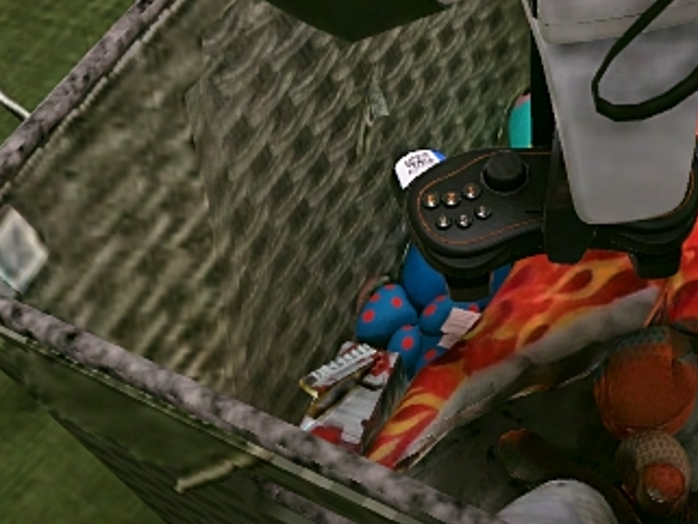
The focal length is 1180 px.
nearest to cam (the black gamepad near (481,201)|the surface at (248,285)): The black gamepad near (481,201)
nearest to cam (the surface at (296,479)|the stuffed animal near (646,409)): The surface at (296,479)
nearest to cam (the surface at (214,214)|the surface at (64,18)): The surface at (214,214)
the surface at (479,225) depth from viewpoint: 541 millimeters
depth to the surface at (581,520): 620 millimeters
the surface at (240,5) depth estimate: 590 millimeters
